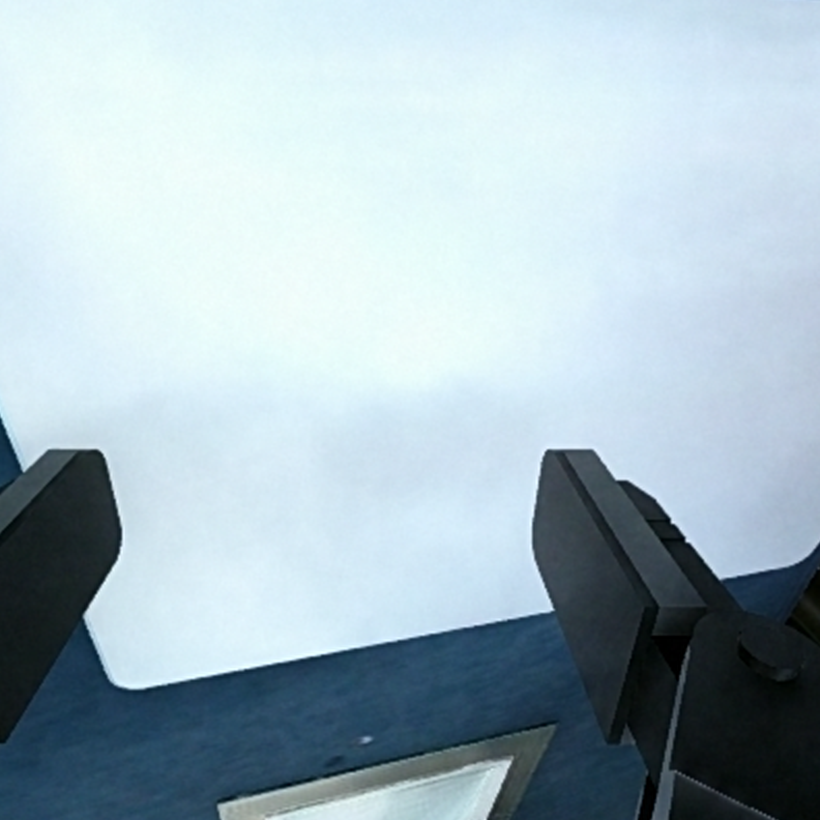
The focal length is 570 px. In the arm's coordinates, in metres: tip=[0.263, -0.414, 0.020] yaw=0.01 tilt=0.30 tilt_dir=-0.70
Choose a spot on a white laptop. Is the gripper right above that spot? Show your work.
White laptop: pixel (216, 237)
Spot straight below the gripper: (293, 357)
Offset right in the image ≈ -0.013 m
Offset up in the image ≈ 0.030 m
Image right, in the arm's axes = (cos(yaw), sin(yaw)) = (cos(0.01), sin(0.01)) = (1.000, 0.010)
Image up, in the arm's axes = (-sin(yaw), cos(yaw)) = (-0.010, 1.000)
Move = offset right × image right + offset up × image up = -0.013 × (1.000, 0.010) + 0.030 × (-0.010, 1.000) = (-0.013, 0.030) m
New position = tip + move = (0.263, -0.414) + (-0.013, 0.030) = (0.250, -0.384) m
Distance to move = √((-0.013)² + 0.030²) = 0.033 m
Lined up (within 0.02 m)? 0.033 ≥ 0.02, so no
